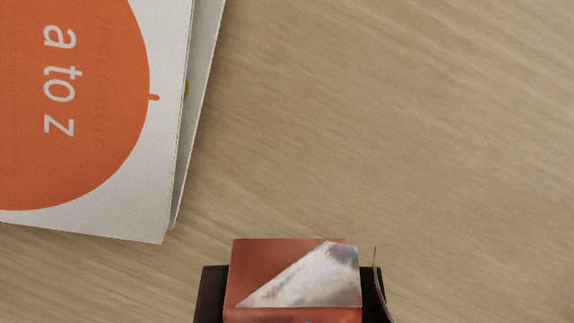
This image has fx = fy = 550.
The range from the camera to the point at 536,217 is 7.3 inches.
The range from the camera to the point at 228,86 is 6.4 inches.
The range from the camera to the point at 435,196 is 7.1 inches.
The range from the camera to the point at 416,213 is 7.2 inches.
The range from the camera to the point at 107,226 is 6.0 inches.
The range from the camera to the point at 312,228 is 7.3 inches.
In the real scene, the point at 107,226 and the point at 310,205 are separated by 2.5 inches, point to point.
